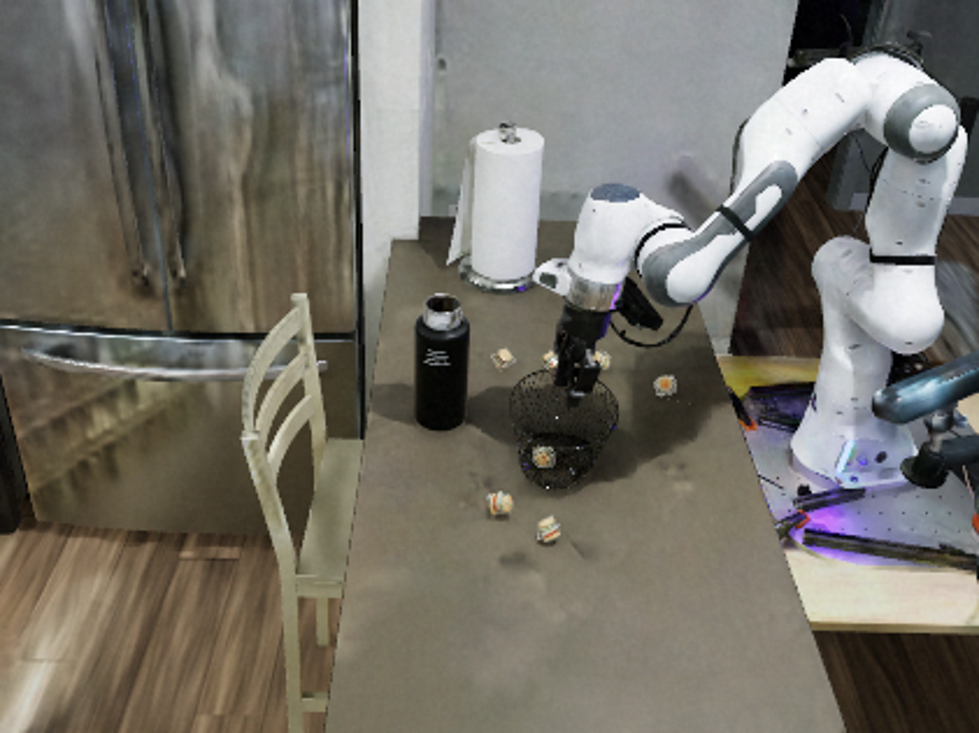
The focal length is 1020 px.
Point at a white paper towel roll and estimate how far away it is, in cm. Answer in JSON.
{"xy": [496, 212], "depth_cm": 202.2}
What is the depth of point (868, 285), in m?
1.576
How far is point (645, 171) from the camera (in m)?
2.967
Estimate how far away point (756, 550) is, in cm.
152.0
